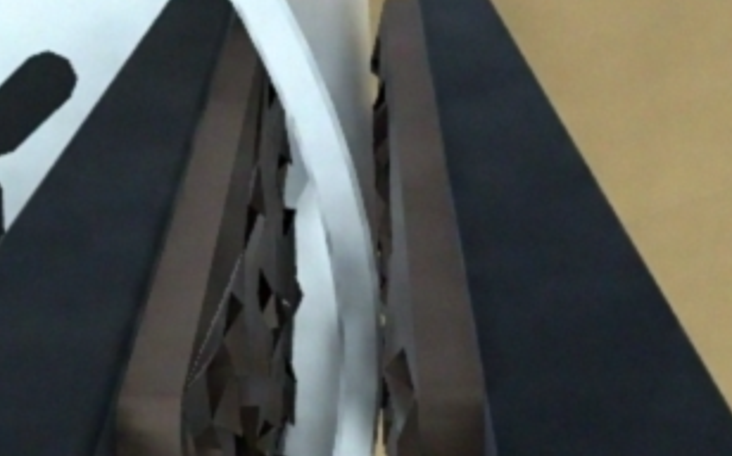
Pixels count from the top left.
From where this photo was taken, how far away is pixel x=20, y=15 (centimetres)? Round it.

11 cm

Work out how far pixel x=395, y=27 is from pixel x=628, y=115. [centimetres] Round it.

10 cm

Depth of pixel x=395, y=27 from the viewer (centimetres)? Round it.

7 cm

